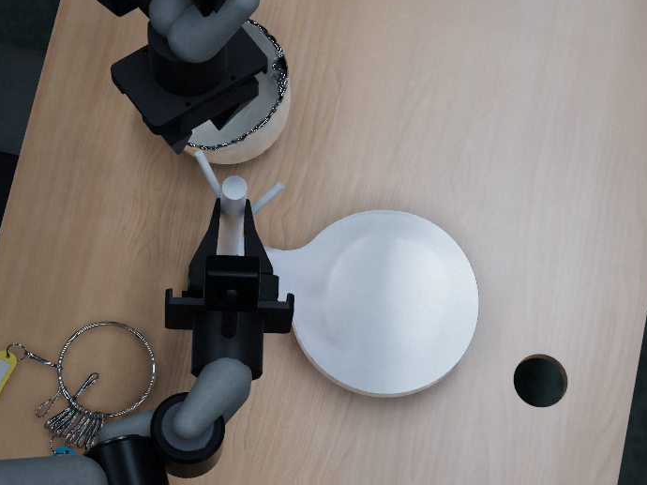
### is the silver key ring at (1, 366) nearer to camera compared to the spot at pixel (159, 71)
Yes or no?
no

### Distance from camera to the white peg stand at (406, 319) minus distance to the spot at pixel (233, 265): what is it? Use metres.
0.31

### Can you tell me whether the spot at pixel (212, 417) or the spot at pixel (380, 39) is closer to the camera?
spot at pixel (212, 417)

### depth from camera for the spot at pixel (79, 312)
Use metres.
1.94

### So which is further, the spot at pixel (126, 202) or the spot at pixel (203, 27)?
spot at pixel (126, 202)

